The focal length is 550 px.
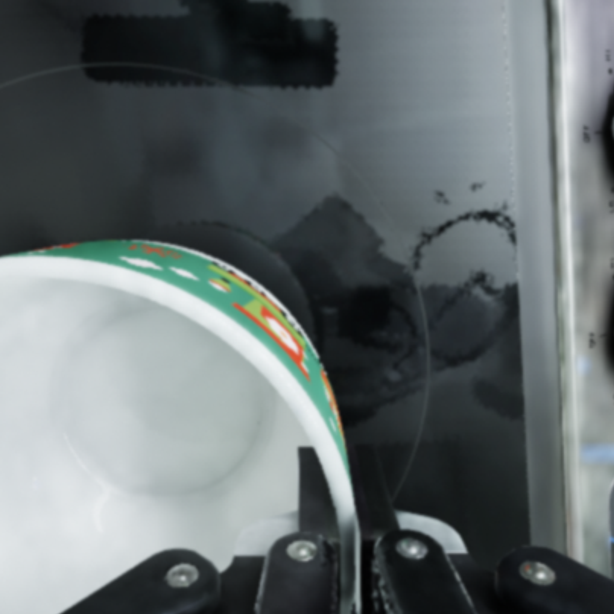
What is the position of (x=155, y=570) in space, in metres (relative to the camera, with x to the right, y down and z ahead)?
(-0.023, 0.041, 0.086)

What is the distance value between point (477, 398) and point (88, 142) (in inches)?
6.98

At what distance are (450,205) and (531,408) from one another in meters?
0.087

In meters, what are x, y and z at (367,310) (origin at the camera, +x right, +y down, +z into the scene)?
(0.023, 0.001, 0.211)

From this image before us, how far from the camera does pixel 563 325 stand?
213 mm

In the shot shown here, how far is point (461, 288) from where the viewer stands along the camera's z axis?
8.32 inches

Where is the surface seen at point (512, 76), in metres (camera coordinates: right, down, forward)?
(0.075, -0.084, 0.197)

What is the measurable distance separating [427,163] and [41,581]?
18.9 cm

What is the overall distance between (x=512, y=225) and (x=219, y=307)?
0.144 metres

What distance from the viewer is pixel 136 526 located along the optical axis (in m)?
0.192

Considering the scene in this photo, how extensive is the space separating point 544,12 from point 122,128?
0.517ft

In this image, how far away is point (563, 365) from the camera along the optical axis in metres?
0.217

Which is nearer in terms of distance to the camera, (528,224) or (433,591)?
(433,591)

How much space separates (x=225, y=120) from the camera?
19.6 cm

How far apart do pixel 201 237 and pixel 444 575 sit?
148 millimetres

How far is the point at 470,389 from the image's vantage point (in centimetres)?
21.9

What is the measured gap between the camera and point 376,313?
21.2cm

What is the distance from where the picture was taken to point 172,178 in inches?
7.82

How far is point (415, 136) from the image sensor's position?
0.200 meters
